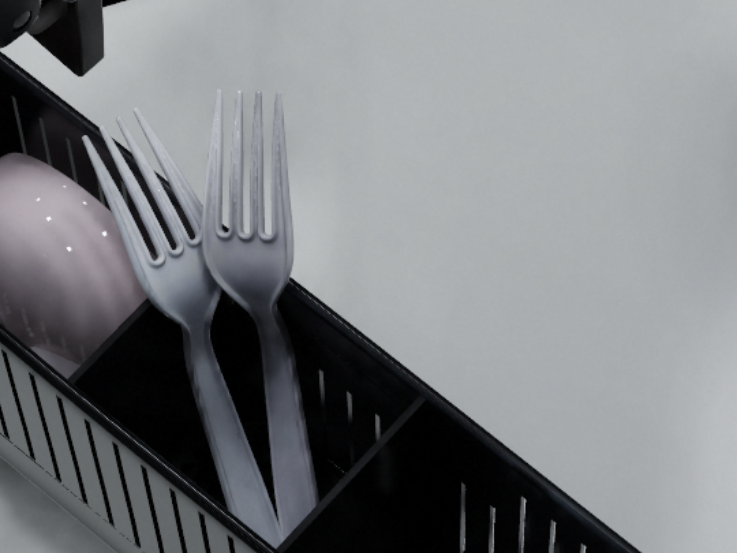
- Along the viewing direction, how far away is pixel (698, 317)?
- I'd estimate 111.6cm.
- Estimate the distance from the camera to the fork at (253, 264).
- About 99.1cm from the camera.
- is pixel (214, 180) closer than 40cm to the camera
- No.
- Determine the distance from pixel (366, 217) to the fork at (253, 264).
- My estimate is 14.3cm.
